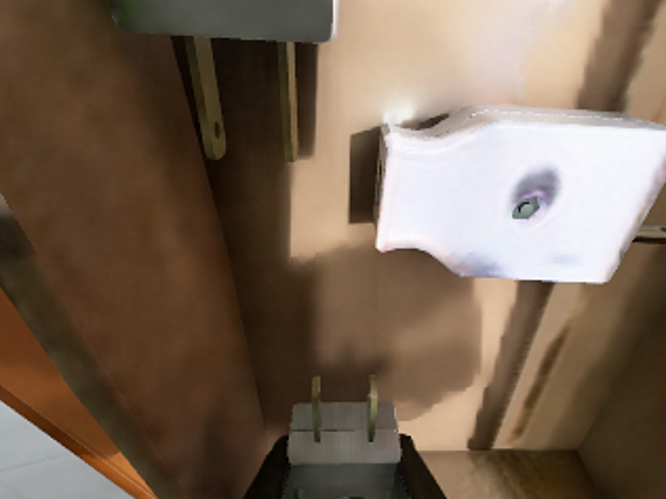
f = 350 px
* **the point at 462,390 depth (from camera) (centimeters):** 10
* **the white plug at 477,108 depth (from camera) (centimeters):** 6
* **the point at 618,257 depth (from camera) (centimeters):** 6
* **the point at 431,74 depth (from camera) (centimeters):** 6
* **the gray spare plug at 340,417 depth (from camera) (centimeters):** 9
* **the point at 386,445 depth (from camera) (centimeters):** 8
